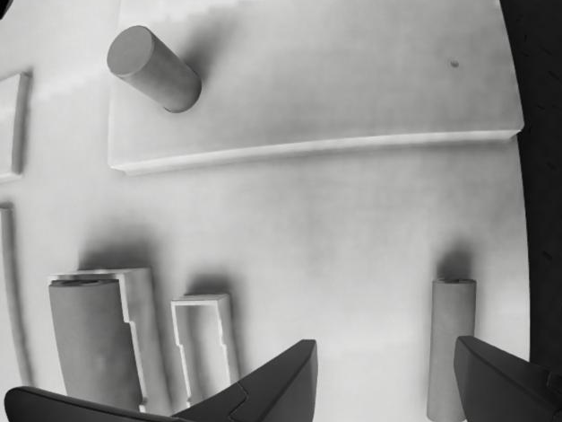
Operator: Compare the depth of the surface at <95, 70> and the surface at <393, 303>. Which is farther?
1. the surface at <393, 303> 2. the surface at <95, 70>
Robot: 2. the surface at <95, 70>
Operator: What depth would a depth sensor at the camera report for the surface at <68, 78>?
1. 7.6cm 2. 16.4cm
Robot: 2. 16.4cm
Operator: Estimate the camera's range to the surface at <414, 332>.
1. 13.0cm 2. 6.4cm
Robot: 1. 13.0cm
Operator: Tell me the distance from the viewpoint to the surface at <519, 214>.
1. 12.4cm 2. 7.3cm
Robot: 1. 12.4cm
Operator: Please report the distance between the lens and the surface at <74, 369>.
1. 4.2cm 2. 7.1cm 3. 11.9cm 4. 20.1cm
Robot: 3. 11.9cm
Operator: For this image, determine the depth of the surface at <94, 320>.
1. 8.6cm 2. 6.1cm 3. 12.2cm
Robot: 3. 12.2cm
